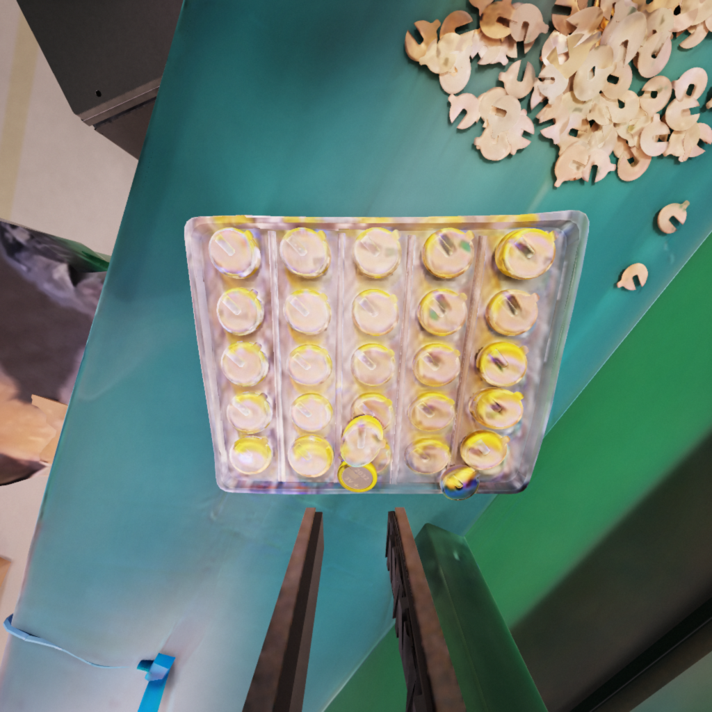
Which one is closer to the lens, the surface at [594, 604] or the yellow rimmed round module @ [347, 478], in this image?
yellow rimmed round module @ [347, 478]
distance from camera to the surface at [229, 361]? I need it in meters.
0.098
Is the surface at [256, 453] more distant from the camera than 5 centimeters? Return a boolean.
True
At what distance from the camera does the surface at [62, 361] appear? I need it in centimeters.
28.4
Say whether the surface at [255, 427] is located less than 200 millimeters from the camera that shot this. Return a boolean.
True
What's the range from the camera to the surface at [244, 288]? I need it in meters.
0.094
